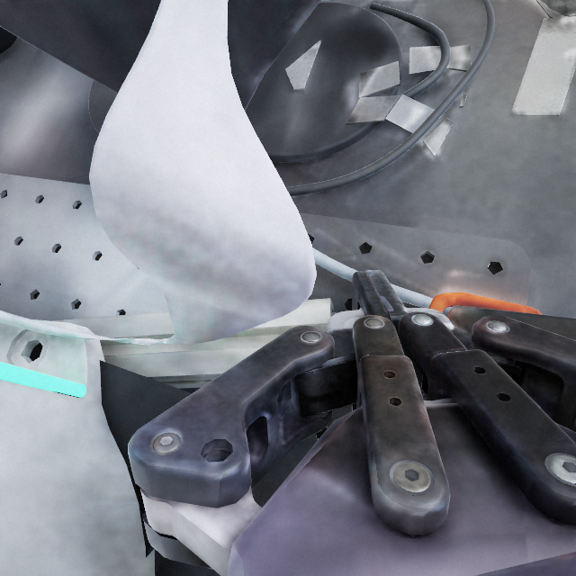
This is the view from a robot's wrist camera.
Camera-to-headset @ (206, 152) range? That's 2.1 inches.
Compare the depth of point (247, 412) and point (490, 208); which is closer to the camera? That's point (247, 412).
Give me the direct distance from the headset @ (206, 152) to point (247, 412). That's roughly 2.4 inches.
